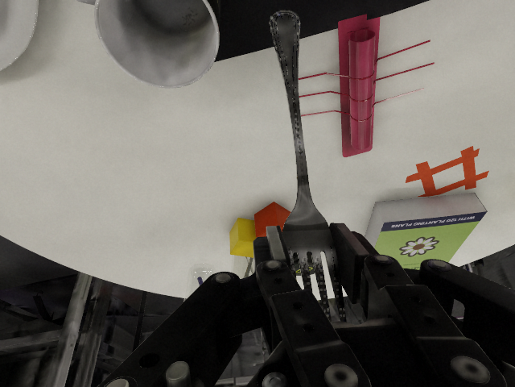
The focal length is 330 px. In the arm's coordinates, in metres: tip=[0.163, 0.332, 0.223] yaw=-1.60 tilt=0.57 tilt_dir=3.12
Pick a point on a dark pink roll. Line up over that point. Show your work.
Dark pink roll: at (360, 31)
Spot straight below the gripper: (261, 22)
Gap right in the picture ≈ 0.105 m
Gap up in the picture ≈ -0.012 m
Picture right, in the arm's axes = (cos(yaw), sin(yaw)) = (cos(-1.60), sin(-1.60)) = (-0.029, -1.000)
Picture up, in the arm's axes = (-sin(yaw), cos(yaw)) = (1.000, -0.029)
Move = gap right × picture right + gap up × picture up = 0.105 × (-0.029, -1.000) + (-0.012) × (1.000, -0.029) = (-0.015, -0.105) m
New position = tip + move = (0.163, 0.332) + (-0.015, -0.105) = (0.148, 0.227) m
Distance to move = √((-0.015)² + (-0.105)²) = 0.106 m
Lined up already (within 0.02 m)? 0.106 ≥ 0.02, so no
